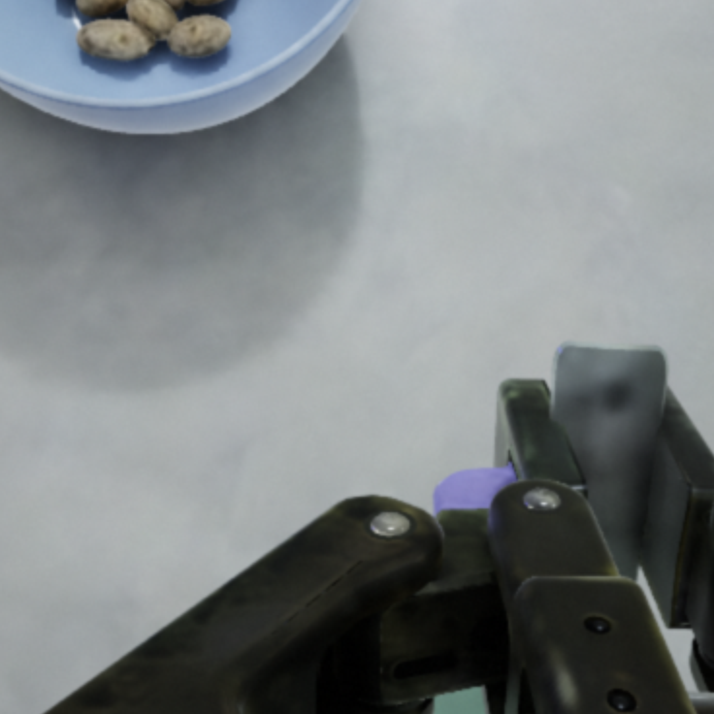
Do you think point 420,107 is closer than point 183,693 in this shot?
No

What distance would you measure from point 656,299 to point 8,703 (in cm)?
24.6

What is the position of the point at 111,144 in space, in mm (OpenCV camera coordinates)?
(-85, -73, 360)

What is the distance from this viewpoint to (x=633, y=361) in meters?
0.145

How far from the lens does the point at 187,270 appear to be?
13.85 inches

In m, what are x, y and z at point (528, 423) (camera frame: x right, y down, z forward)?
(0.025, 0.009, 0.149)

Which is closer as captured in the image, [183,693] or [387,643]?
[183,693]

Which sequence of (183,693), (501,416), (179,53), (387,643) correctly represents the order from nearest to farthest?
(183,693) → (387,643) → (501,416) → (179,53)

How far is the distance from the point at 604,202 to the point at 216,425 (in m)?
0.153

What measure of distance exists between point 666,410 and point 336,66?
0.807 ft

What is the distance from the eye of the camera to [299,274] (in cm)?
35.2

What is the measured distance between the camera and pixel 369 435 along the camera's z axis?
0.342 m

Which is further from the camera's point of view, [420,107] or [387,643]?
[420,107]

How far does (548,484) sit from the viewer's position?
0.127 m

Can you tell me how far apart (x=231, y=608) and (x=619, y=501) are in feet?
0.231

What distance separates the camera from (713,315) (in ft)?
1.153

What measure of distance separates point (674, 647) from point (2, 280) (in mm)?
250

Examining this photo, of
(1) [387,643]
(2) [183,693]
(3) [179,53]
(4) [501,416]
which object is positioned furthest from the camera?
(3) [179,53]

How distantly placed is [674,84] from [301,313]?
15.6 centimetres

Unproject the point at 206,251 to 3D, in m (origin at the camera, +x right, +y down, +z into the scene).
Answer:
(-0.051, -0.036, 0.353)

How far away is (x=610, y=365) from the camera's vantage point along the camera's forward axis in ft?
0.476

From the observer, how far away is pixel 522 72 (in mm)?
367

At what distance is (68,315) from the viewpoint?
34.8cm
